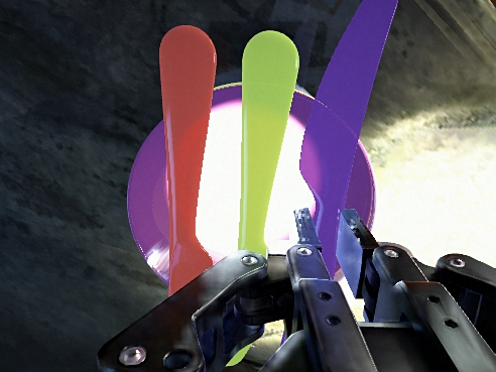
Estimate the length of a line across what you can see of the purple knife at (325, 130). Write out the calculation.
True span ≈ 2.1 cm
Edges: (306, 126), (358, 138)
Span in the image = √((358 − 306)² + (138 − 126)²) = 53 px
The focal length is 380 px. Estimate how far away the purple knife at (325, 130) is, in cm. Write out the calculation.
Depth = focal length × true span ÷ span in the image = 380 × 2.1 ÷ 53 = 15.1 cm
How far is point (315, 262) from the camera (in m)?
0.119
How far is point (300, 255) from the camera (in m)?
0.122
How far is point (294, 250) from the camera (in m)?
0.125
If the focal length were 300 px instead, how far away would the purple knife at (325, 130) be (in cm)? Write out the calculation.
Depth = focal length × true span ÷ span in the image = 300 × 2.1 ÷ 53 = 11.9 cm
